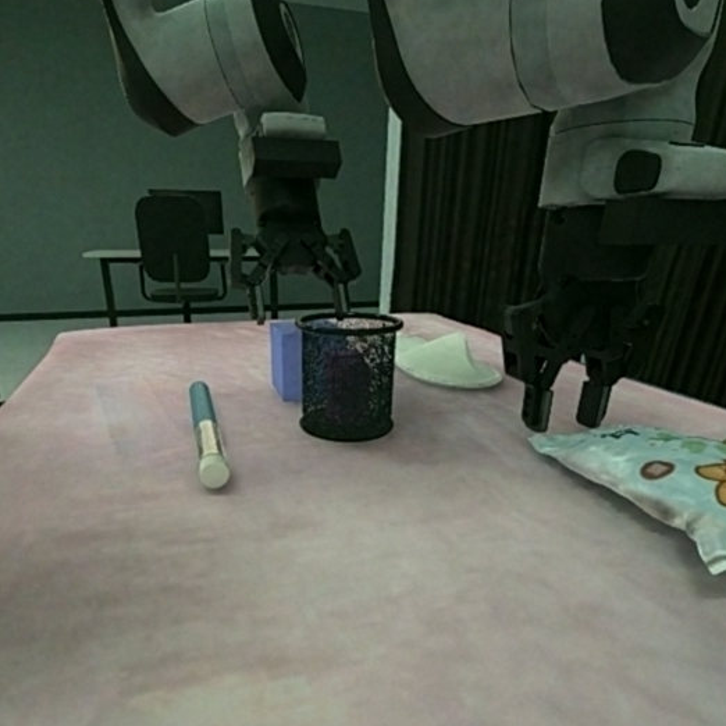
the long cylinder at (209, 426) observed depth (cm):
38
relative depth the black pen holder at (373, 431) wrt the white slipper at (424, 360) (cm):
-20
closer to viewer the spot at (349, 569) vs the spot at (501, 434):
spot at (349, 569)
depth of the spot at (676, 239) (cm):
32
